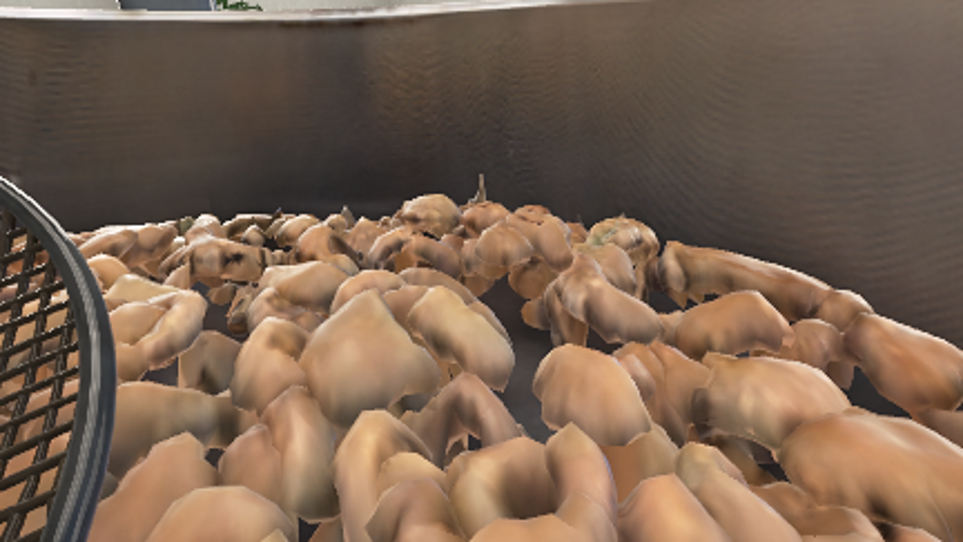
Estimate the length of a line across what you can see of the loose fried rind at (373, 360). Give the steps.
Actual size: about 3.0 cm
Edge pixels: (318, 405), (407, 333)
Apparent size = sqrt((407 - 318)^2 + (405 - 333)^2) = 114 px
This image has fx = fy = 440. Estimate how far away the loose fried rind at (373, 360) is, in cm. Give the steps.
Distance from the camera = focal length * actual size / apparent size = 440 * 3.0 / 114 = 11.6 cm
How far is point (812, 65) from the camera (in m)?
0.187
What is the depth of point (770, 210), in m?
0.202
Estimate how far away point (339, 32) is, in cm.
26.9
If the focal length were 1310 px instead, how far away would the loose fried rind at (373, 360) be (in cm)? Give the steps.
Distance from the camera = focal length * actual size / apparent size = 1310 * 3.0 / 114 = 34.5 cm
